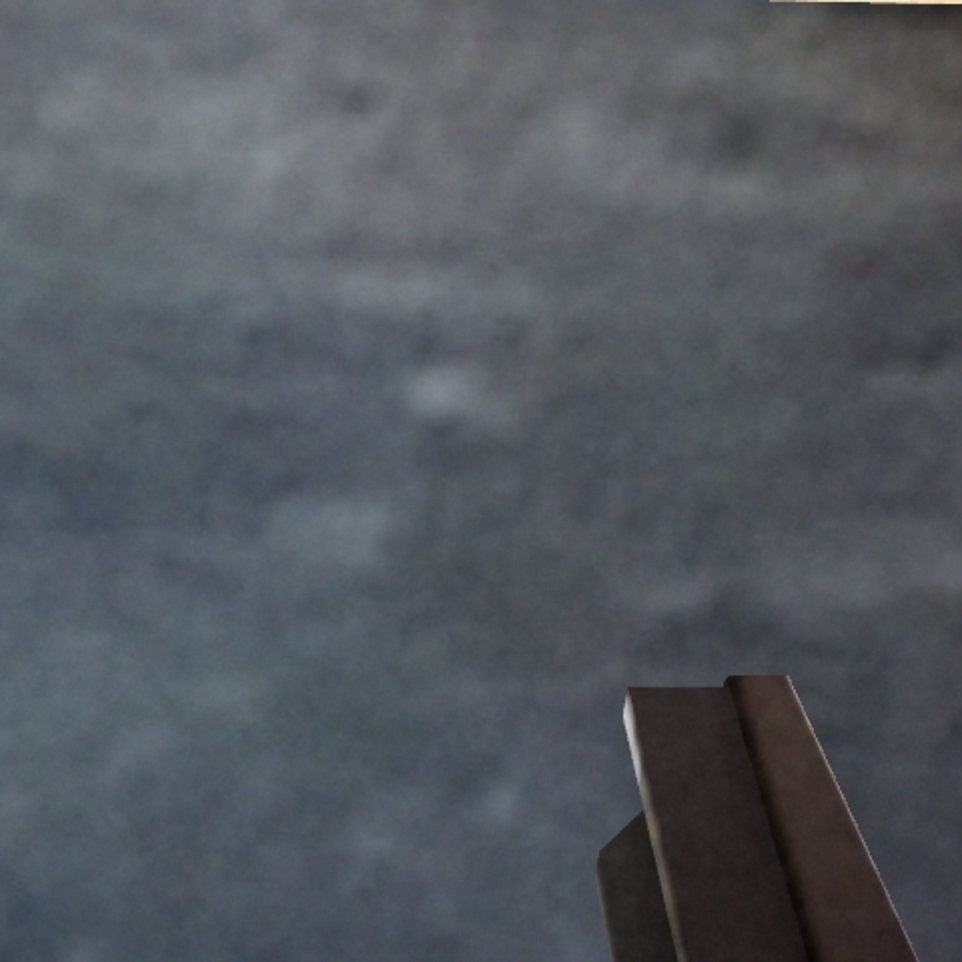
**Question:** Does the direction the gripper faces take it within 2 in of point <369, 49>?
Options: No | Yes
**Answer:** Yes

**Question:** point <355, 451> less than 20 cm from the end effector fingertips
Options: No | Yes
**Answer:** Yes

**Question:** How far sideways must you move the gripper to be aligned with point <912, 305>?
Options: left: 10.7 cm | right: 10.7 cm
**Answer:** right: 10.7 cm

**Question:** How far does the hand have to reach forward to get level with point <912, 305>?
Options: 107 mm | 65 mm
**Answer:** 107 mm

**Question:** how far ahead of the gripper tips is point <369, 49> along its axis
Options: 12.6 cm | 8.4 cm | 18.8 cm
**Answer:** 12.6 cm

